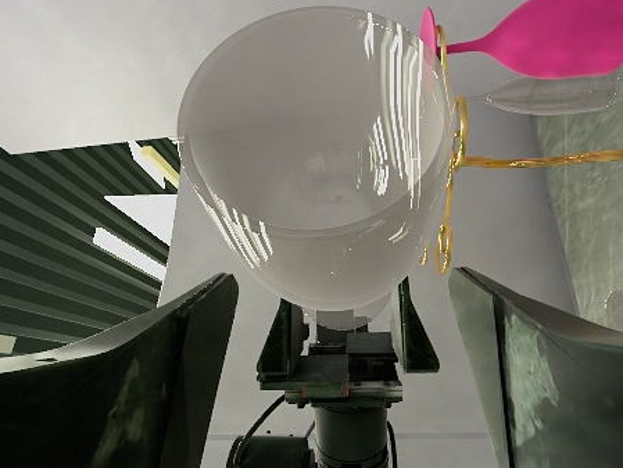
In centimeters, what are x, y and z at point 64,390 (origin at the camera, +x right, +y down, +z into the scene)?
(-4.7, 3.0, 7.0)

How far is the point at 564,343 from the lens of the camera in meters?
0.07

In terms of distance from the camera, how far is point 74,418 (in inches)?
2.85

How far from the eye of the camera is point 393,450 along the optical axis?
29.2cm

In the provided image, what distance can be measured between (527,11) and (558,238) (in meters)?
0.56

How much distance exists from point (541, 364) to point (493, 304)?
0.077 ft

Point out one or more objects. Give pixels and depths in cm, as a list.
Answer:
- pink wine glass (554, 34): 29.1 cm
- clear wine glass (346, 143): 14.6 cm

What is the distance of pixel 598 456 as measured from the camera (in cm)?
6.2

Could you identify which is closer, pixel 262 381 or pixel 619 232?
pixel 262 381

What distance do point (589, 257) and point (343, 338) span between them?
538mm

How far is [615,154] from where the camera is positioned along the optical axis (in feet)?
1.10

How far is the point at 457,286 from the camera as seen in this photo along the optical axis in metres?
0.14

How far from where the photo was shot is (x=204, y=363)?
125mm

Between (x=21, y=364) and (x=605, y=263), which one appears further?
(x=605, y=263)

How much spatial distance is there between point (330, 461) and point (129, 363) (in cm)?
23.2

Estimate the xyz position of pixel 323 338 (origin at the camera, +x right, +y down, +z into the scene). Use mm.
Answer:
(14, 105, 359)

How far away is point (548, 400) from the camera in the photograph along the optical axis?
78 mm
